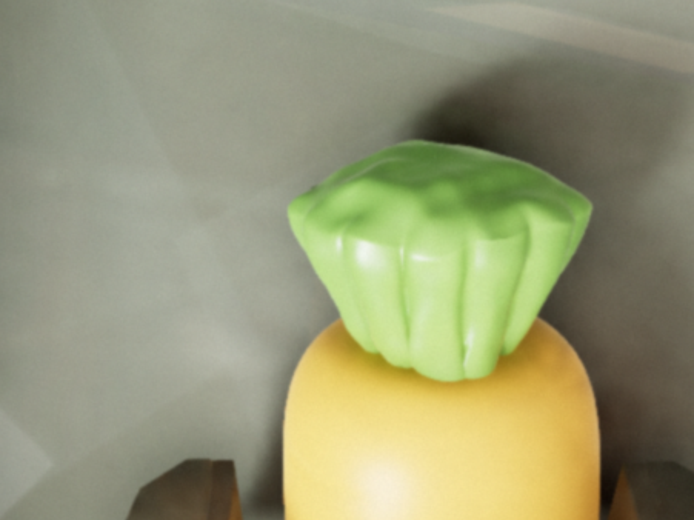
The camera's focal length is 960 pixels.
Checking pixel (328, 345) against pixel (83, 485), the farther from the camera turns out to be pixel (83, 485).
The distance from the camera to pixel (39, 362) comes out to 13.5 cm.
Ranking pixel (374, 200) and pixel (62, 137) by depth, the farther comes out as pixel (62, 137).
Looking through the camera, pixel (266, 516) is about 14.0 cm away.
Relative to the camera, pixel (42, 273) sits at a depth of 13.1 cm.
Taking depth into account, pixel (374, 200) and pixel (266, 516) are 6.4 cm apart.
